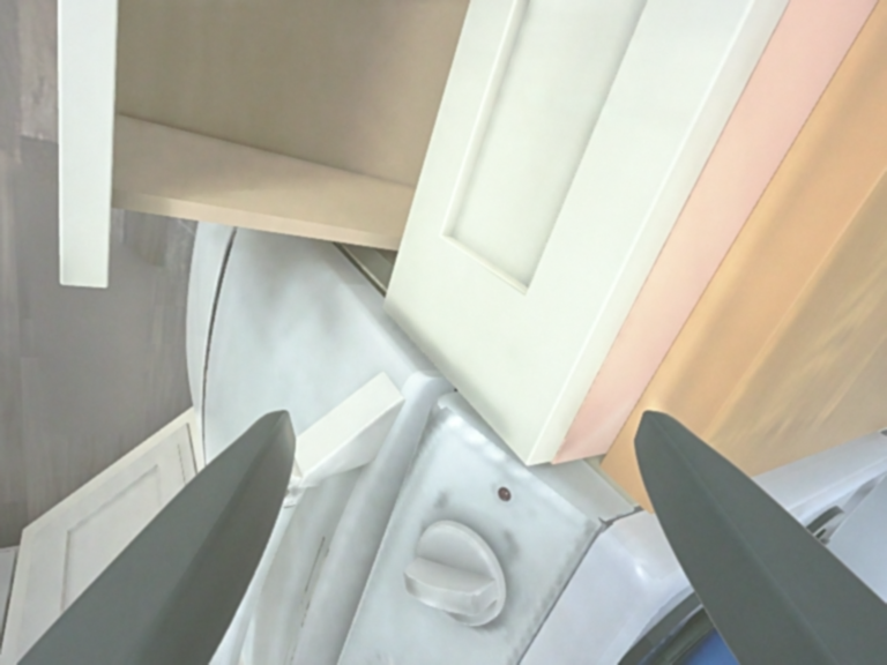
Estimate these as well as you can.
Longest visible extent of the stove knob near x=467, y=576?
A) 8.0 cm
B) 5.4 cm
B
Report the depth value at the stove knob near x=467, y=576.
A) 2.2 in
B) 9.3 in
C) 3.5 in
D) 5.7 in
B
